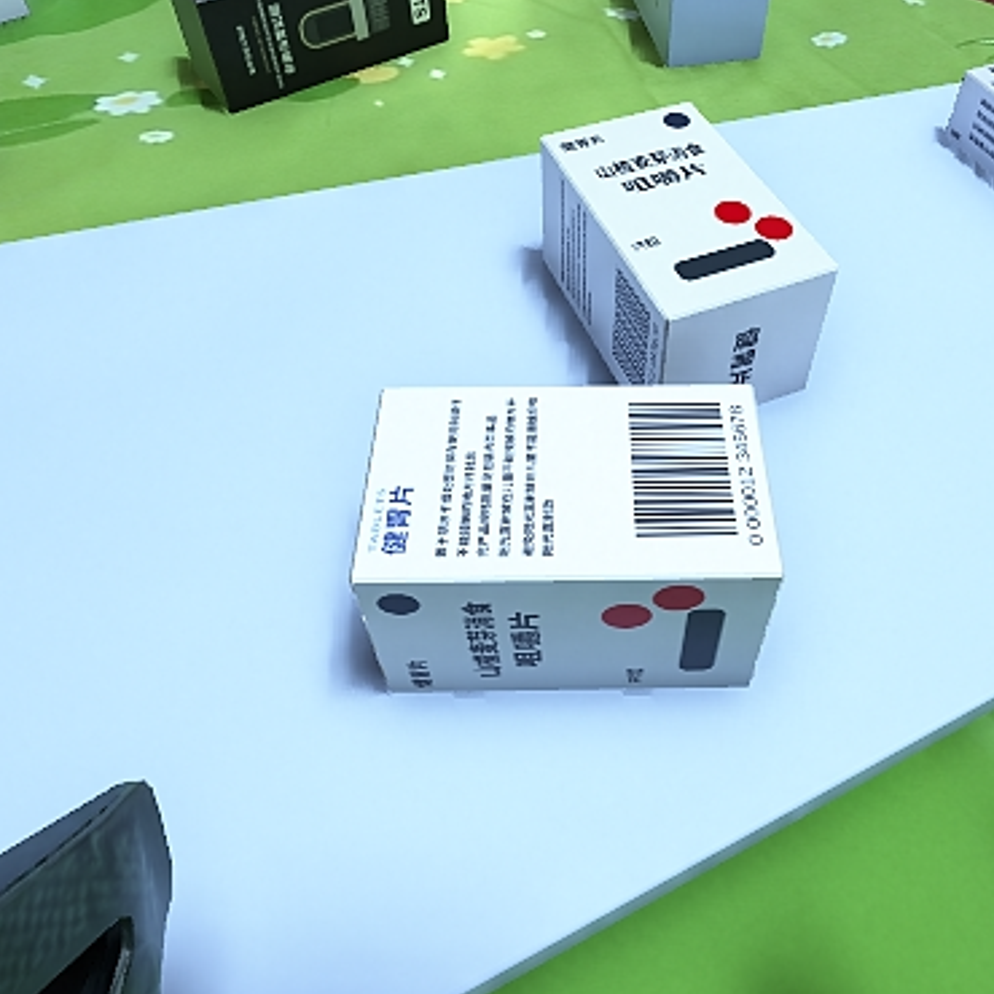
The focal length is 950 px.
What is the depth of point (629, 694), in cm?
17.4
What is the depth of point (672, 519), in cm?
15.1
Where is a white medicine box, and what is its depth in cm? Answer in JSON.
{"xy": [627, 237], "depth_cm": 20.0}
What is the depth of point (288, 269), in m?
0.25
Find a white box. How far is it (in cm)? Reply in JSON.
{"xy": [646, 519], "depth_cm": 15.1}
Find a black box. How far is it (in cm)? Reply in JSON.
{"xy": [307, 9], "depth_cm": 30.9}
